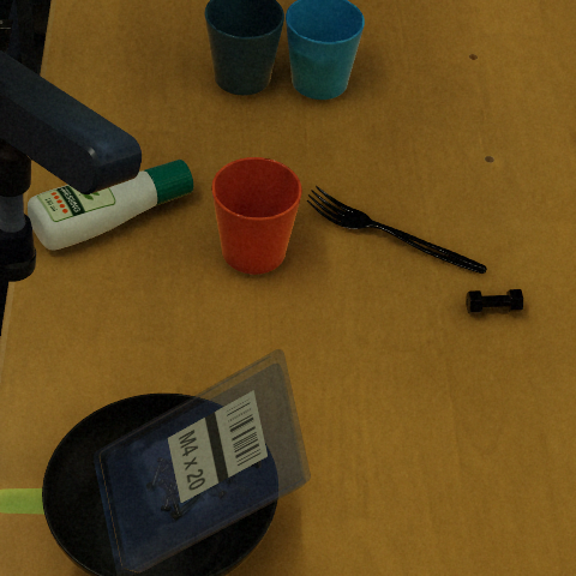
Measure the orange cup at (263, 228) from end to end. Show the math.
Physical size ≈ 10.3 cm
Opposite edges: (251, 157), (270, 270)
Size in the image = √((270 − 251)² + (270 − 157)²) = 115 px
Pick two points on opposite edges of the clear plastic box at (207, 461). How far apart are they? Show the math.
Physical size ≈ 16.1 cm
Opposite edges: (105, 516), (297, 413)
Size in the image = √((297 − 105)² + (516 − 413)²) = 218 px
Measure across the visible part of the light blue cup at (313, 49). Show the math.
Physical size ≈ 6.7 cm
Opposite edges: (289, 49), (357, 49)
Size in the image = 357 − 289 = 68 px
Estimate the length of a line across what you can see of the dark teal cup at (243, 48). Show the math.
Physical size ≈ 6.6 cm
Opposite edges: (210, 48), (277, 48)
Size in the image = 277 − 210 = 67 px
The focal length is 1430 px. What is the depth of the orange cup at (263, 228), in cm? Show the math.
Depth = focal length × physical size ÷ size in the image = 1430 × 10.3 ÷ 115 = 128.1 cm
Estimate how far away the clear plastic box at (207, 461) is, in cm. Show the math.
Depth = focal length × physical size ÷ size in the image = 1430 × 16.1 ÷ 218 = 105.6 cm
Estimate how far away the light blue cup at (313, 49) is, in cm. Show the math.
Depth = focal length × physical size ÷ size in the image = 1430 × 6.7 ÷ 68 = 140.9 cm
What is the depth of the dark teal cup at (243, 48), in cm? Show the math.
Depth = focal length × physical size ÷ size in the image = 1430 × 6.6 ÷ 67 = 140.9 cm
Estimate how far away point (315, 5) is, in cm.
143.7
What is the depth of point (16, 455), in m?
1.128
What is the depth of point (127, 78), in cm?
144.5
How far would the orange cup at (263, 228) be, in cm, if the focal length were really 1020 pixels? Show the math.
Depth = focal length × physical size ÷ size in the image = 1020 × 10.3 ÷ 115 = 91.4 cm
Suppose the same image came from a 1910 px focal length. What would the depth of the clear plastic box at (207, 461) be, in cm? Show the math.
Depth = focal length × physical size ÷ size in the image = 1910 × 16.1 ÷ 218 = 141.1 cm
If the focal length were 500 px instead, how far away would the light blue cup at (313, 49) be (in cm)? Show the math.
Depth = focal length × physical size ÷ size in the image = 500 × 6.7 ÷ 68 = 49.3 cm
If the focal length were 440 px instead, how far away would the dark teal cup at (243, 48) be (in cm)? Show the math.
Depth = focal length × physical size ÷ size in the image = 440 × 6.6 ÷ 67 = 43.3 cm
